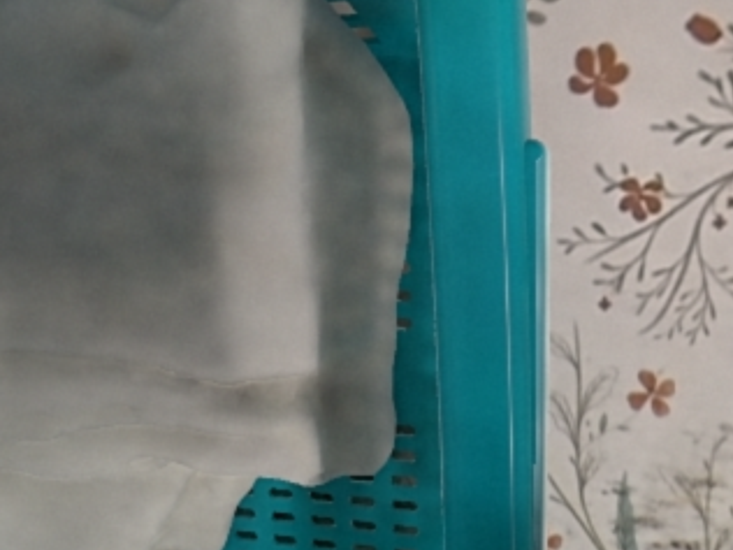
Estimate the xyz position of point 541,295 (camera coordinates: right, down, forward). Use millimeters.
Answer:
(25, 3, 86)

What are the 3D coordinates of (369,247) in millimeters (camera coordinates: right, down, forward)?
(4, -7, 176)

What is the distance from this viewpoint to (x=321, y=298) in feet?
0.558

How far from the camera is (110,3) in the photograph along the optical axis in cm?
14.5

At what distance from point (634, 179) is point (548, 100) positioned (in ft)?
0.109

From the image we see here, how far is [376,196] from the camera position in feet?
0.569

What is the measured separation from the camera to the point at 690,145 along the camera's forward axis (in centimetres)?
16.6

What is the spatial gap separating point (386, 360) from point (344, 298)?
2.6cm

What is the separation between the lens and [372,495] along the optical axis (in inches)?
8.60

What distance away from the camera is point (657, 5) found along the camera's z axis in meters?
0.164

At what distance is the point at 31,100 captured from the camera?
0.137 metres

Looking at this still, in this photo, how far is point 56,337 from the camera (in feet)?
0.521

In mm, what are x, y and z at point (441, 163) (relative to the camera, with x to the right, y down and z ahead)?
(11, -14, 85)

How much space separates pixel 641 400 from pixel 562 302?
1.49 inches

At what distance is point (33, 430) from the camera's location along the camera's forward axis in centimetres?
17.0
